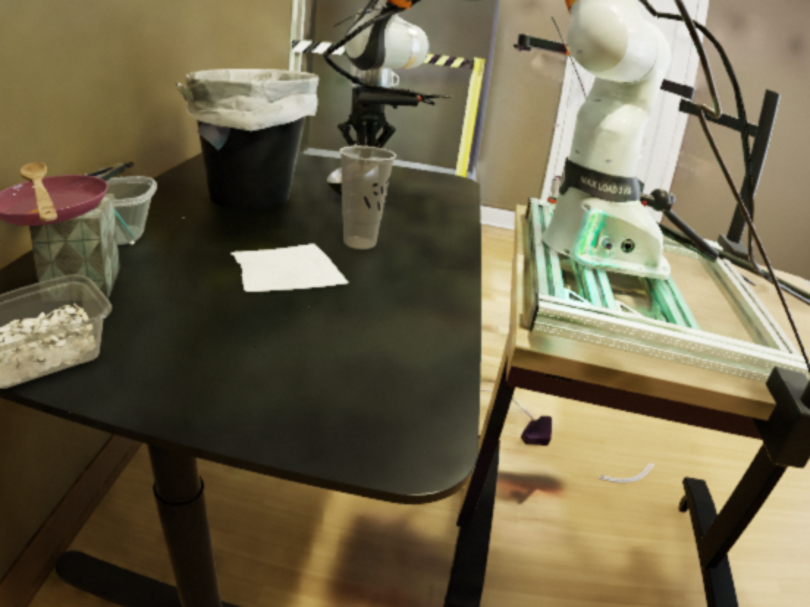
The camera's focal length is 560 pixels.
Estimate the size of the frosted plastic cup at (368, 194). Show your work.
Actual size ~ 18.7 cm
Edges: (368, 146), (368, 248)
Size in the image = 248 - 146 = 102 px
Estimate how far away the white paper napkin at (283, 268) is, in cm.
96.0
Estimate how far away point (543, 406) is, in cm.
178.5
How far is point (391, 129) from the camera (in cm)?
120.2
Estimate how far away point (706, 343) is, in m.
0.625
